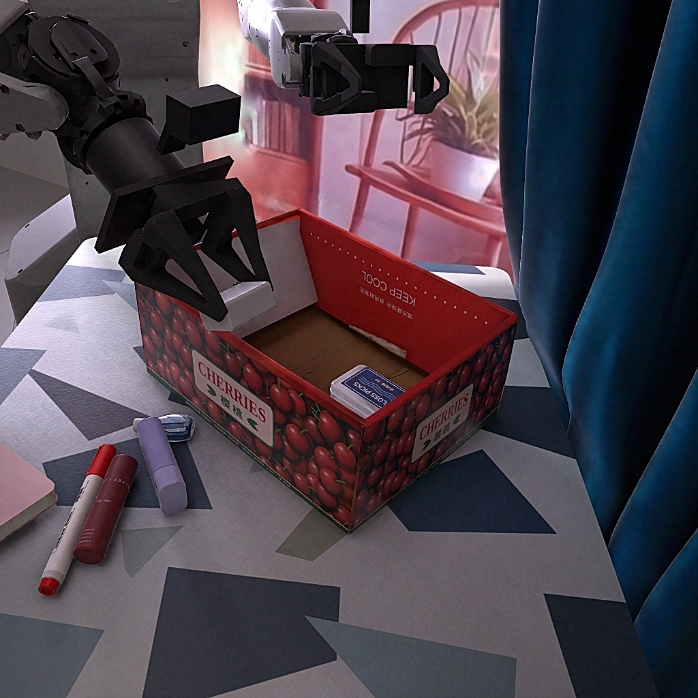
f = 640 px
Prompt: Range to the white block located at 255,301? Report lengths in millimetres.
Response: 465 mm.

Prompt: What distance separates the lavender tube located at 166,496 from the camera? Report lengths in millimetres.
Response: 508 mm.

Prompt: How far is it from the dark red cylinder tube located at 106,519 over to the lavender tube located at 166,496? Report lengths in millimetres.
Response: 46 mm.

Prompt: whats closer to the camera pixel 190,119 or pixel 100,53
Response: Pixel 190,119.

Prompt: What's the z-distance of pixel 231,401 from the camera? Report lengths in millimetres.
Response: 560 mm.

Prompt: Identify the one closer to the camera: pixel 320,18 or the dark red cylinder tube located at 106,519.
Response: The dark red cylinder tube located at 106,519.

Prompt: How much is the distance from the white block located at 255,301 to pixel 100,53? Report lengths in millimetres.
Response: 210 mm.

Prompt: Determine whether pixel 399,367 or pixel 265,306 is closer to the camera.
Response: Pixel 265,306.

